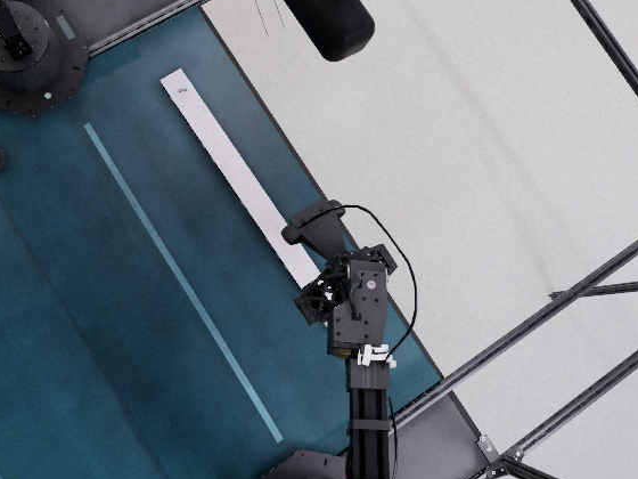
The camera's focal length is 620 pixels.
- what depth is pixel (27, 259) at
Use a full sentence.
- Looking through the camera, pixel (27, 259) is about 104.3cm away.
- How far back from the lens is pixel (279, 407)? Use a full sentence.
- Pixel (279, 407) has a depth from the camera of 106.7cm.
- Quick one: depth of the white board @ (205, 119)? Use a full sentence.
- Measured from the camera, the white board @ (205, 119) is 111.0cm away.
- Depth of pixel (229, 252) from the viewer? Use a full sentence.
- Relative to the camera, pixel (229, 252) sits at a depth of 109.5cm.
